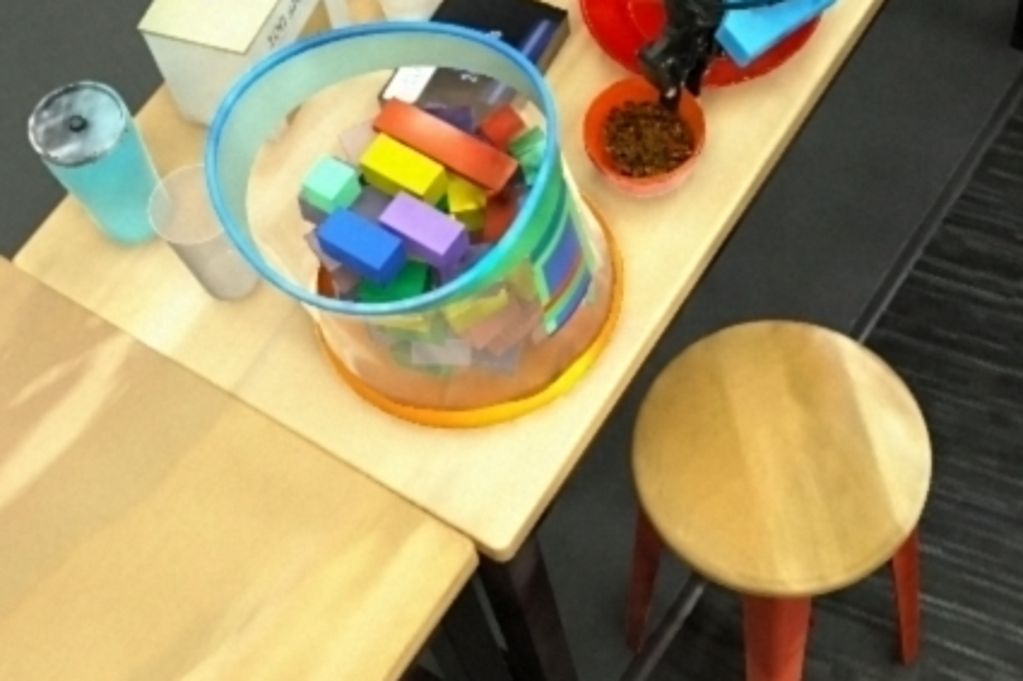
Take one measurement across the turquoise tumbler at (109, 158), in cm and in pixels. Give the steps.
Actual size ≈ 8.3 cm
Opposite edges: (67, 187), (141, 137)
Size in pixels = √((141 − 67)² + (187 − 137)²) = 89 px
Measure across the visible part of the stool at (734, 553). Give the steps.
Actual size ≈ 35.0 cm
Opposite edges: (633, 551), (916, 559)
Size in pixels = √((916 − 633)² + (559 − 551)²) = 283 px
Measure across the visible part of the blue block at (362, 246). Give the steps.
Actual size ≈ 7.6 cm
Opposite edges: (322, 224), (401, 268)
Size in pixels = √((401 − 322)² + (268 − 224)²) = 90 px
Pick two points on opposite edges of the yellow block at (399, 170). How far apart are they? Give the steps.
Actual size ≈ 7.5 cm
Opposite edges: (366, 153), (443, 194)
Size in pixels = √((443 − 366)² + (194 − 153)²) = 87 px
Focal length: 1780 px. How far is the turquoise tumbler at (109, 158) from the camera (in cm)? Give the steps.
Depth = focal length × actual size / size in pixels = 1780 × 8.3 / 89 = 166.0 cm
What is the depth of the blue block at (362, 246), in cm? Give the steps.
Depth = focal length × actual size / size in pixels = 1780 × 7.6 / 90 = 150.3 cm
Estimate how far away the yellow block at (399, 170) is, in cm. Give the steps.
Depth = focal length × actual size / size in pixels = 1780 × 7.5 / 87 = 153.4 cm
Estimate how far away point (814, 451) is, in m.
1.953
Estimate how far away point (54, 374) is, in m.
1.712
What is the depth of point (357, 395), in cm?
167.8
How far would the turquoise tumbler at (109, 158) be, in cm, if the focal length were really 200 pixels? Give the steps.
Depth = focal length × actual size / size in pixels = 200 × 8.3 / 89 = 18.7 cm
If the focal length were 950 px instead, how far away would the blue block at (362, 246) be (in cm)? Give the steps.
Depth = focal length × actual size / size in pixels = 950 × 7.6 / 90 = 80.2 cm
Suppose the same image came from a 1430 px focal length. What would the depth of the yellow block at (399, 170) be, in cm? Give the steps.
Depth = focal length × actual size / size in pixels = 1430 × 7.5 / 87 = 123.3 cm
